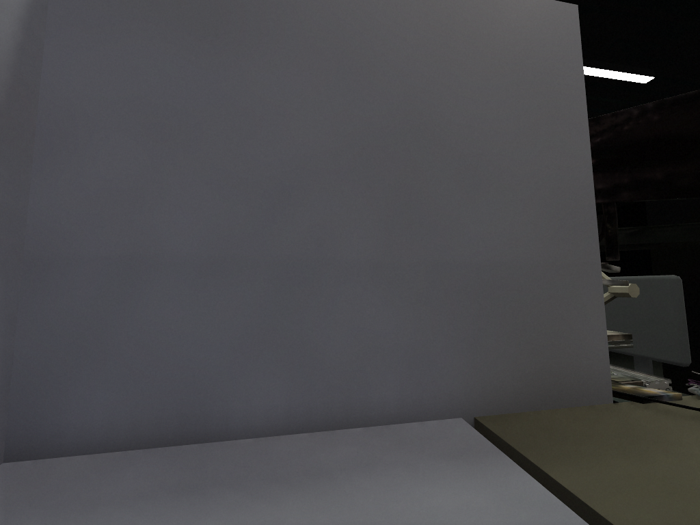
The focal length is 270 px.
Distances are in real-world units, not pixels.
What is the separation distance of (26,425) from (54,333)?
134 millimetres

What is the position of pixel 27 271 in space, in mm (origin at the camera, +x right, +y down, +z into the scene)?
(-494, 14, 410)

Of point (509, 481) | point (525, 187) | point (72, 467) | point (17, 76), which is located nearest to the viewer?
point (509, 481)

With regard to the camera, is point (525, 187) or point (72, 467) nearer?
point (72, 467)

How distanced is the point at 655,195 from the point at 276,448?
0.98 m

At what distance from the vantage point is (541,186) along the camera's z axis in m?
0.58

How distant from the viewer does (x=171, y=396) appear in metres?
0.43

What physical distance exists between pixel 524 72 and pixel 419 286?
21.46 inches

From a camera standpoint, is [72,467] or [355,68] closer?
[72,467]

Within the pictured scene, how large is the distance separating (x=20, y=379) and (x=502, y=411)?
80.2 centimetres

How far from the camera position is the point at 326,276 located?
48.6cm

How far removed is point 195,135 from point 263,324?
35.2cm

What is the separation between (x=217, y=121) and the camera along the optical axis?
1.566ft

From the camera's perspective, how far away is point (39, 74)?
17.10 inches

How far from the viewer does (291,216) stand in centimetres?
48.5

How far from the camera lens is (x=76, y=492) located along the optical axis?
329 millimetres

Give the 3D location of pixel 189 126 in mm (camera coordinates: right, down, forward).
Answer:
(-281, -239, 469)

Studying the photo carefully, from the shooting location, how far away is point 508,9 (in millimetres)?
608

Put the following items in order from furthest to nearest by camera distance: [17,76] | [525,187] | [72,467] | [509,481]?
[525,187] → [17,76] → [72,467] → [509,481]

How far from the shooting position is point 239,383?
0.45 m

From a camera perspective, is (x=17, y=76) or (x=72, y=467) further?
(x=17, y=76)

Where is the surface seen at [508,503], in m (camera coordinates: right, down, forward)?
(0.182, 0.277, 0.307)

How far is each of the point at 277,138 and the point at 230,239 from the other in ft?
0.67
